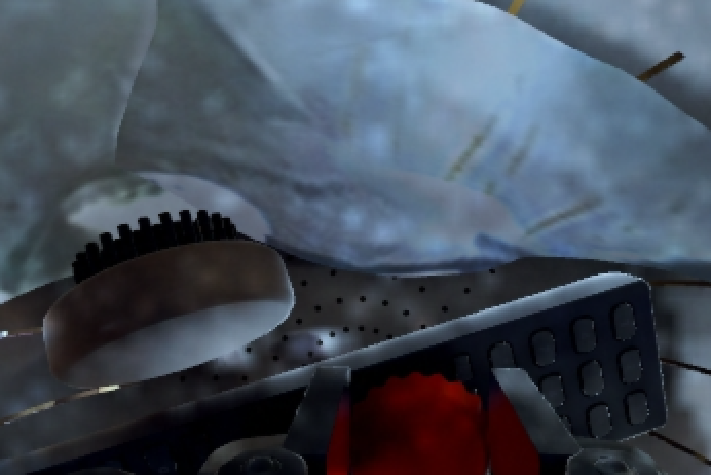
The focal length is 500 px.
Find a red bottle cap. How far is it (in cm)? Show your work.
Pixel: (407, 457)
Edges: (349, 447), (491, 447)
Size in the image = 491 − 349 = 142 px
Physical size ≈ 3.0 cm
Depth = focal length × physical size ÷ size in the image = 500 × 3.0 ÷ 142 = 10.6 cm
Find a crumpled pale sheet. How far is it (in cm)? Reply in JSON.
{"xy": [249, 79], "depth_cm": 9.9}
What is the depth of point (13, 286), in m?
0.12
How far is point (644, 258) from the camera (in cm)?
11.7
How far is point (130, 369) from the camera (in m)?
0.13
